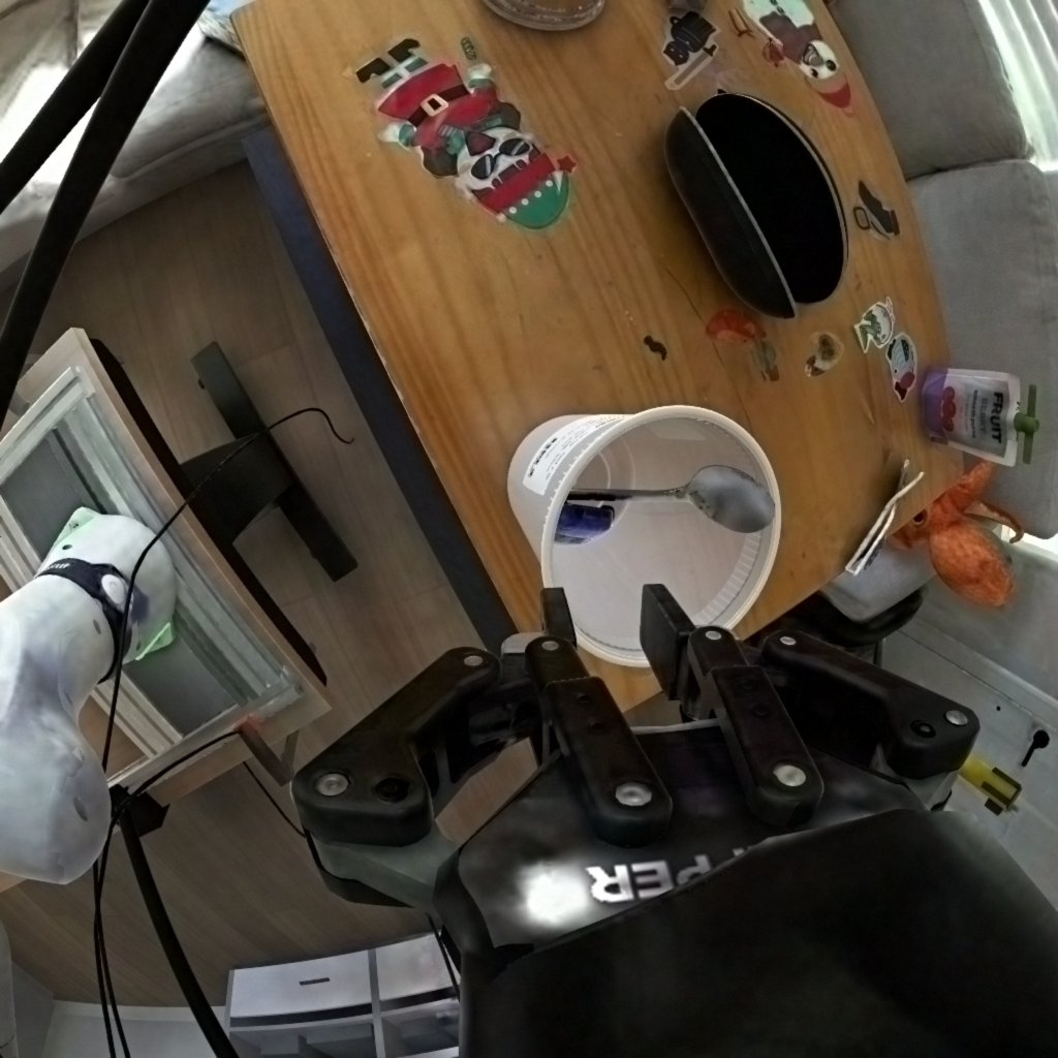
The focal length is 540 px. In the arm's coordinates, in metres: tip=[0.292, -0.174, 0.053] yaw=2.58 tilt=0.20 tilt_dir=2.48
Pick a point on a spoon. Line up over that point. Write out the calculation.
Spoon: pixel (712, 496)
Going straight down, the gripper lands at: (531, 534)
Gap right in the image ~ 0.090 m
Gap up in the image ~ 0.016 m
Image right, in the arm's axes = (cos(yaw), sin(yaw)) = (cos(2.58), sin(2.58)) = (-0.846, 0.533)
Image up, in the arm's axes = (-sin(yaw), cos(yaw)) = (-0.533, -0.846)
Move = gap right * image right + gap up * image up = 0.090 * (-0.846, 0.533) + 0.016 * (-0.533, -0.846) = (-0.085, 0.034) m
New position = tip + move = (0.292, -0.174) + (-0.085, 0.034) = (0.207, -0.140) m
Distance to move = sqrt((-0.085)**2 + 0.034**2) = 0.092 m
Already lined up (within 0.02 m)? 0.092 >= 0.02, so no
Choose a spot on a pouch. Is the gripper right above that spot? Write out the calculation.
Pouch: pixel (968, 406)
Going straight down, the gripper lands at: (531, 534)
Gap right in the image ~ 0.413 m
Gap up in the image ~ 0.073 m
Image right, in the arm's axes = (cos(yaw), sin(yaw)) = (cos(2.58), sin(2.58)) = (-0.846, 0.533)
Image up, in the arm's axes = (-sin(yaw), cos(yaw)) = (-0.533, -0.846)
Move = gap right * image right + gap up * image up = 0.413 * (-0.846, 0.533) + 0.073 * (-0.533, -0.846) = (-0.388, 0.158) m
New position = tip + move = (0.292, -0.174) + (-0.388, 0.158) = (-0.096, -0.016) m
Distance to move = sqrt((-0.388)**2 + 0.158**2) = 0.419 m
Lined up (within 0.02 m)? 0.419 >= 0.02, so no
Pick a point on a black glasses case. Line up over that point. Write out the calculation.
Black glasses case: pixel (756, 151)
Going straight down, the gripper lands at: (531, 534)
Gap right in the image ~ 0.188 m
Gap up in the image ~ 0.248 m
Image right, in the arm's axes = (cos(yaw), sin(yaw)) = (cos(2.58), sin(2.58)) = (-0.846, 0.533)
Image up, in the arm's axes = (-sin(yaw), cos(yaw)) = (-0.533, -0.846)
Move = gap right * image right + gap up * image up = 0.188 * (-0.846, 0.533) + 0.248 * (-0.533, -0.846) = (-0.291, -0.110) m
New position = tip + move = (0.292, -0.174) + (-0.291, -0.110) = (0.001, -0.284) m
Distance to move = sqrt((-0.291)**2 + (-0.110)**2) = 0.311 m
Already lined up (within 0.02 m)? 0.311 >= 0.02, so no
